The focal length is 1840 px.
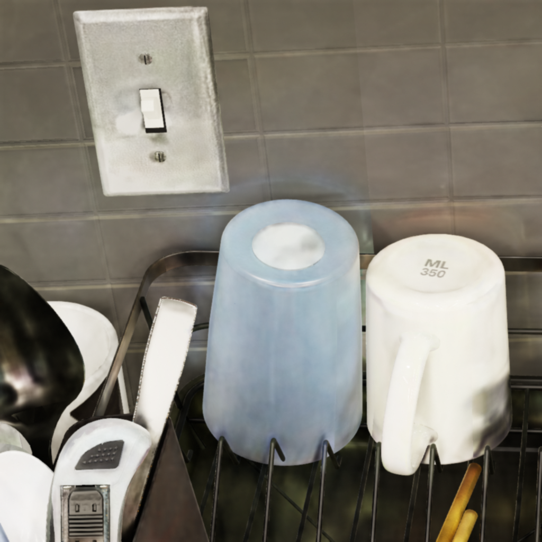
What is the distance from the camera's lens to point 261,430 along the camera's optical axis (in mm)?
964

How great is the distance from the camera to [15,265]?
104.7cm

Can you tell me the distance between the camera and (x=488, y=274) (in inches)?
36.57

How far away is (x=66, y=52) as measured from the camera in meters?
0.960

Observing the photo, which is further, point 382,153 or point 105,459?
point 382,153

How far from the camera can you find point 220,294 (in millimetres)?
937

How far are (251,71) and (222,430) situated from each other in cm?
19.1

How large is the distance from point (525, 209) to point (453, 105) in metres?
0.077

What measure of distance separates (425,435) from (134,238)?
0.203 meters

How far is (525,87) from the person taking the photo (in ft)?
3.121

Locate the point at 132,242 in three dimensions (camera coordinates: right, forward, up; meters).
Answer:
(-0.077, 1.030, 0.016)

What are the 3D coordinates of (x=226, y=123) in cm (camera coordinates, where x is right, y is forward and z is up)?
(-2.4, 97.9, 7.8)

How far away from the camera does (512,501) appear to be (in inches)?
39.02

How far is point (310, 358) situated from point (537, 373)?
0.614 ft

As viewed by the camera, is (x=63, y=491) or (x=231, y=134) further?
(x=231, y=134)

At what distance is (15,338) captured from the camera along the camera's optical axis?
83.4cm
